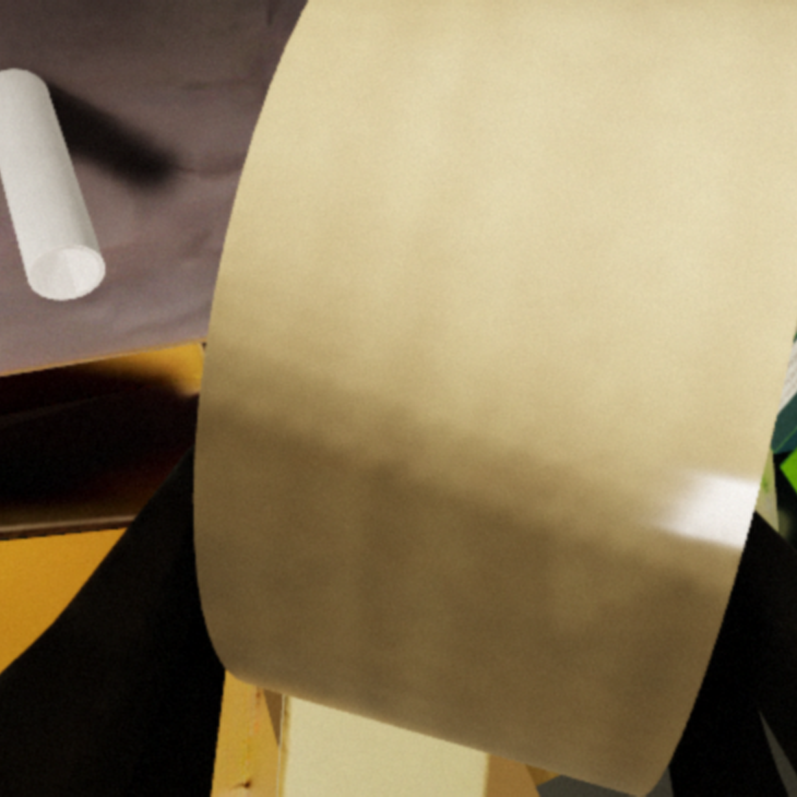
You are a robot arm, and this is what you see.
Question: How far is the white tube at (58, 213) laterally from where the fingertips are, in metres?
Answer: 0.128 m to the left

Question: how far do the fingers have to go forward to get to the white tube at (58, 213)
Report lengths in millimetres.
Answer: 229 mm

